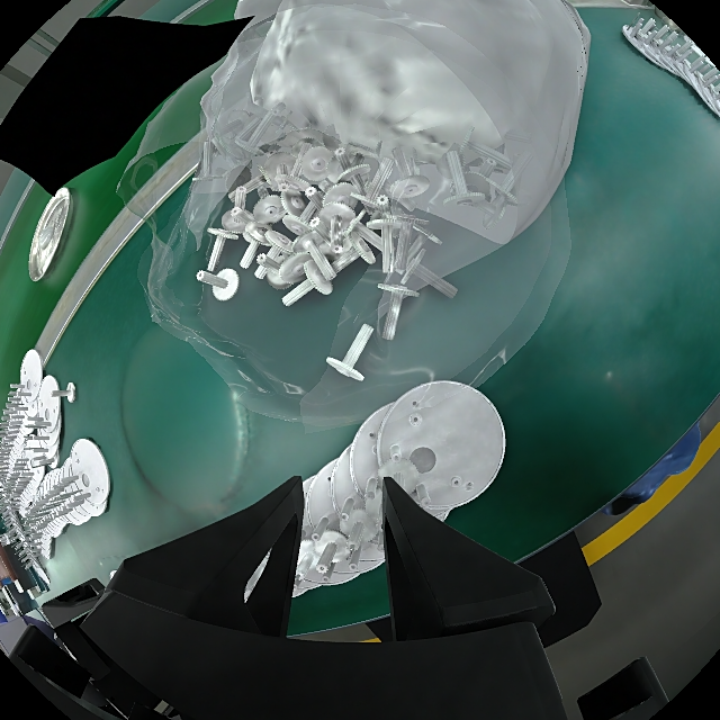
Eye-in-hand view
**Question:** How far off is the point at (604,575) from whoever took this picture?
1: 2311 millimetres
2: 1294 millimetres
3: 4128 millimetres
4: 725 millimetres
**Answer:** 4

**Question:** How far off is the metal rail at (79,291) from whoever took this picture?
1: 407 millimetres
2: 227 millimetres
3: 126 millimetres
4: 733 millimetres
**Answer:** 2

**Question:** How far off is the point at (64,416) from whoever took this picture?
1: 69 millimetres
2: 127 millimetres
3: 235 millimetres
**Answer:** 3

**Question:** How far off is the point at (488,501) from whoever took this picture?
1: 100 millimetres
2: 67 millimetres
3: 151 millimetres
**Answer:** 3

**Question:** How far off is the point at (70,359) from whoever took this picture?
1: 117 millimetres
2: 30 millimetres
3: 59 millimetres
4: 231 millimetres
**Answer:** 4

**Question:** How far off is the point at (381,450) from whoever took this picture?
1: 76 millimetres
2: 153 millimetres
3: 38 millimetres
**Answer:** 2

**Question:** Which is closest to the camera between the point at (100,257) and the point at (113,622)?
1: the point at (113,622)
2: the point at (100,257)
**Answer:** 1

